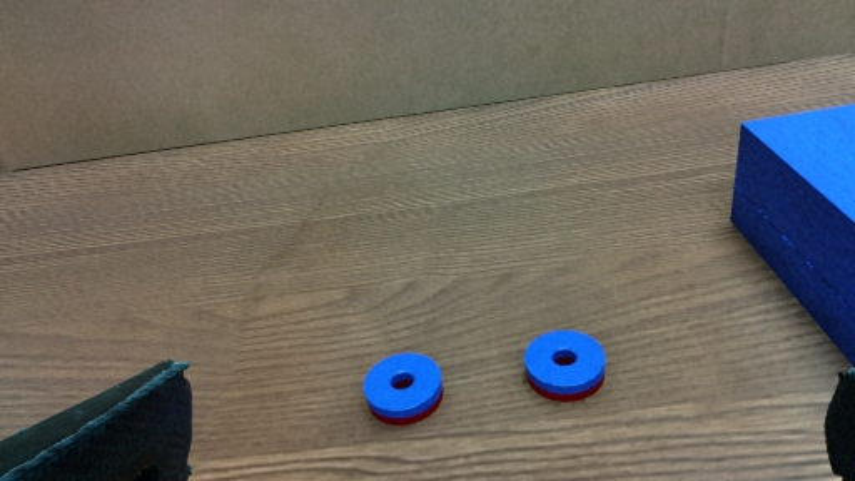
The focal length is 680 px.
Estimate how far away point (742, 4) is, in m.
0.580
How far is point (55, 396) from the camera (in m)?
0.375
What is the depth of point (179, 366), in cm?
9.2
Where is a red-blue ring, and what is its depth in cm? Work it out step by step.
Pixel: (540, 369)
Edges: (524, 366), (604, 366)
Apparent size = 604 - 524 = 80 px
Real size ≈ 3.7 cm
Depth = focal length * real size / apparent size = 680 * 3.7 / 80 = 31.4 cm
